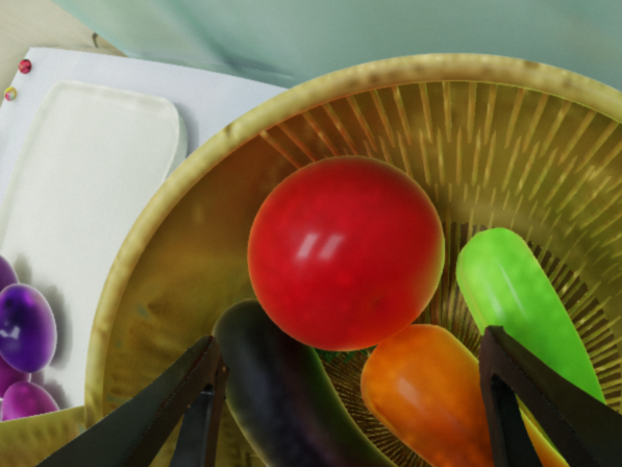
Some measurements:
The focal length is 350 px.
Question: narrower than 10 centimeters, the red toy tomato located at (361,226)? Write 1 for yes and 0 for no.
Answer: 1

Question: Estimate depth: the dark purple onion located at (27,330). I need it in centimeters.
Answer: Around 18.7 centimeters

